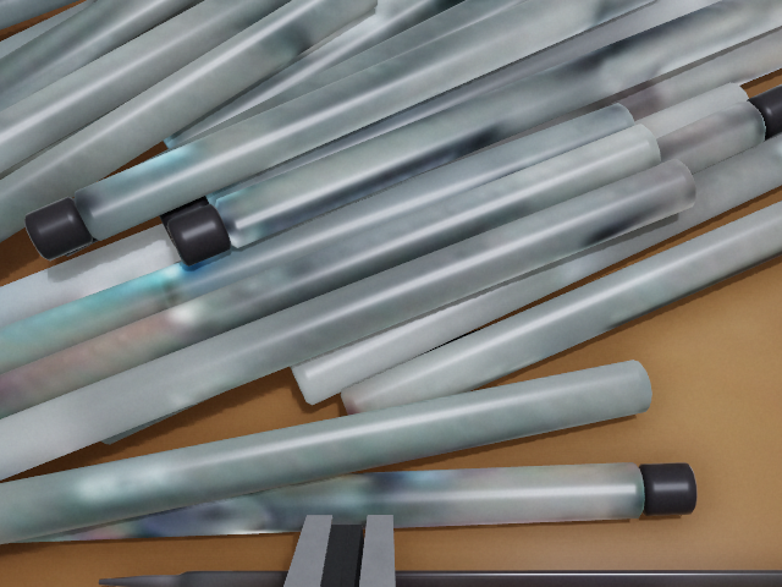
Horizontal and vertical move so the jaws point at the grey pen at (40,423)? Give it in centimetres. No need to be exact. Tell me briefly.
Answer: Go 5 cm left and 2 cm up.
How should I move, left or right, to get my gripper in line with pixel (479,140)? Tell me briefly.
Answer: Right, I think.
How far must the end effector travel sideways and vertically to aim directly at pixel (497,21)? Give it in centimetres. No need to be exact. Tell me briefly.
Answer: Needs 3 cm right and 8 cm up to point at pixel (497,21).
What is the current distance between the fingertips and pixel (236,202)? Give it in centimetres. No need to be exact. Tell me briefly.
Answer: 6 cm in a straight line.
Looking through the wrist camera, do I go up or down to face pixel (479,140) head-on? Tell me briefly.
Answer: Up, in the image.
